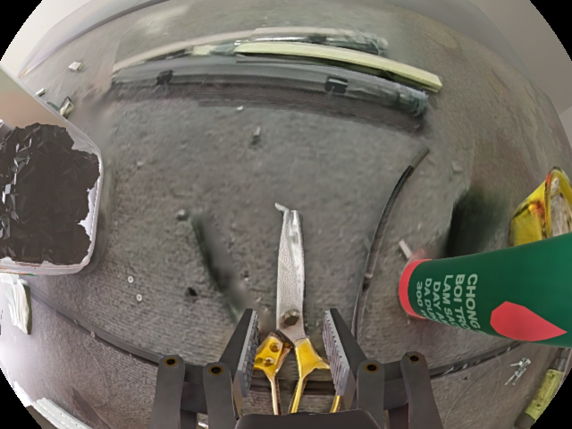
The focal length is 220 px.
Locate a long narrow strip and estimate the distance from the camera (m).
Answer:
(337, 37), 0.214 m

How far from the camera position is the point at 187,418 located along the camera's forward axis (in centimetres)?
6.3

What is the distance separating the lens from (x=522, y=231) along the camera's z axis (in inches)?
5.66

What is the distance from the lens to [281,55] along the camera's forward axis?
0.21 metres

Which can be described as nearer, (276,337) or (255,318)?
(255,318)

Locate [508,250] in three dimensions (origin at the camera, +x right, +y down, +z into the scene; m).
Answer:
(0.105, 0.017, 0.067)

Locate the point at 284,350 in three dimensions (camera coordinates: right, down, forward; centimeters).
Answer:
(-0.1, 10.2, 14.6)

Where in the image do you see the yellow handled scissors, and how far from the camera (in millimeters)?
(292,283), 162 millimeters

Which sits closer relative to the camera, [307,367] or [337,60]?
[307,367]

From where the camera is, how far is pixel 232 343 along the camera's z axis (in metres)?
0.10

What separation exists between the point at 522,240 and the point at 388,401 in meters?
0.23

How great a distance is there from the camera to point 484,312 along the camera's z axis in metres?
0.07

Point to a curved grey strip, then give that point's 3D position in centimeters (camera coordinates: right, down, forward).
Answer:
(360, 308), at (5.7, 7.2, 15.4)

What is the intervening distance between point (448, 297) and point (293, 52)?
26.3cm

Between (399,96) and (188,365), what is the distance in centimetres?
27.3

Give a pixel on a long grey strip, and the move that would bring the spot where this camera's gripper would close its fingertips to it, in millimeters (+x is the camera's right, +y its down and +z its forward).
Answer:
(298, 89), offset (9, -192, 61)

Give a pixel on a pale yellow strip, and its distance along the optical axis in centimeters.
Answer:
(313,51), 20.3 centimeters

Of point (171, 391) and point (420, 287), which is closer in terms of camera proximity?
point (171, 391)

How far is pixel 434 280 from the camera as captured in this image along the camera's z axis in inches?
4.62

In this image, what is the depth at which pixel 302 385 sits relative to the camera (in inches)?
5.45

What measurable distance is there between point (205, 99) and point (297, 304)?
8.41 inches

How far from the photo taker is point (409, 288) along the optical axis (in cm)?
14.7
